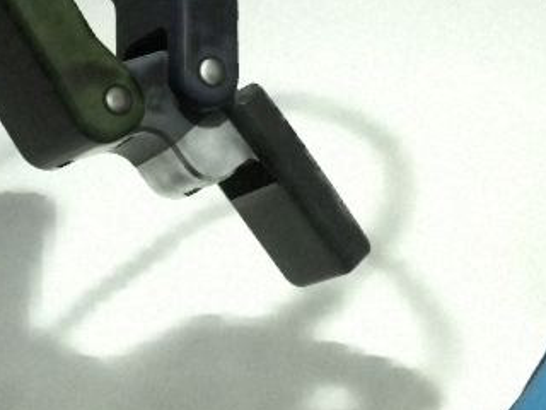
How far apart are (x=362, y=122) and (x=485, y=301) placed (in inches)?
4.30

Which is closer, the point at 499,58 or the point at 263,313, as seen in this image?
the point at 263,313

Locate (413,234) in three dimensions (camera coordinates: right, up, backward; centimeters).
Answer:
(4.4, -0.9, -62.9)

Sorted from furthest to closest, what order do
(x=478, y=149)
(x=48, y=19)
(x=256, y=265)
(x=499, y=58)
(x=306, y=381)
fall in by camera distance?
(x=499, y=58) > (x=478, y=149) > (x=256, y=265) > (x=306, y=381) > (x=48, y=19)

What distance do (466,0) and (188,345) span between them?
0.748 ft

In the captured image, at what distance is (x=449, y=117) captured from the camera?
2.251ft

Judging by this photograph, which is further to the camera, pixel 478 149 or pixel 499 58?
pixel 499 58

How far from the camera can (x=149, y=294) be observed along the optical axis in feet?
1.994

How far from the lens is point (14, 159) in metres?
0.674

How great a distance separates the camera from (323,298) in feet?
1.978

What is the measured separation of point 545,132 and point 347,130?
2.65 inches

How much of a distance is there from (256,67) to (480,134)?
9.1 cm

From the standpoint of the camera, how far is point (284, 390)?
568 mm

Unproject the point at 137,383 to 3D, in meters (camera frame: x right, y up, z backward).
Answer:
(-0.039, -0.051, -0.573)

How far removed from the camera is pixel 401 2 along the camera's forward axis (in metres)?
0.755

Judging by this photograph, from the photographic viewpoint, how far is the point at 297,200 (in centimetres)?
35.0

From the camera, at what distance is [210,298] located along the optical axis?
60.5cm

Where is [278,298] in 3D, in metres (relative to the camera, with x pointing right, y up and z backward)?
(0.002, -0.028, -0.604)

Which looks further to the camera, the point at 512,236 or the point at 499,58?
the point at 499,58

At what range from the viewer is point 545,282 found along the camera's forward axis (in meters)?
0.605

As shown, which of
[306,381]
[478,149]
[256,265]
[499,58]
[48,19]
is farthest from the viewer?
[499,58]
